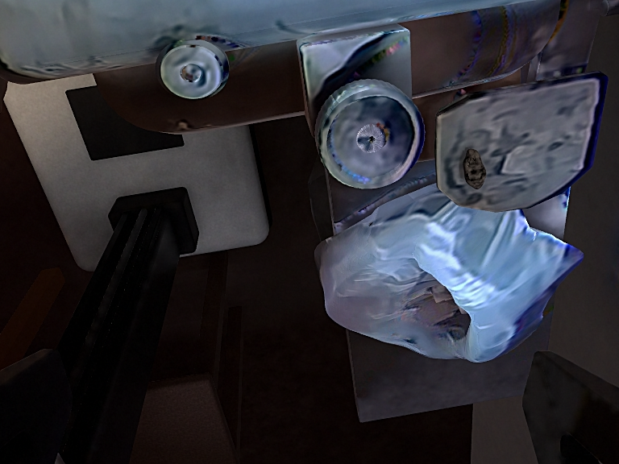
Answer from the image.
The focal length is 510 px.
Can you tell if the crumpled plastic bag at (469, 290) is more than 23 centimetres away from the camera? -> Yes
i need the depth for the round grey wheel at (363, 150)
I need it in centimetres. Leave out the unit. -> 23
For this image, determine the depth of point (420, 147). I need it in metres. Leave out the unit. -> 0.23
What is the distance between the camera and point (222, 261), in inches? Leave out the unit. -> 53
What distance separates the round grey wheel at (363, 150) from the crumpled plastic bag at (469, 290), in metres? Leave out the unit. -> 0.25
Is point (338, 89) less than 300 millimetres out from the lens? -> Yes
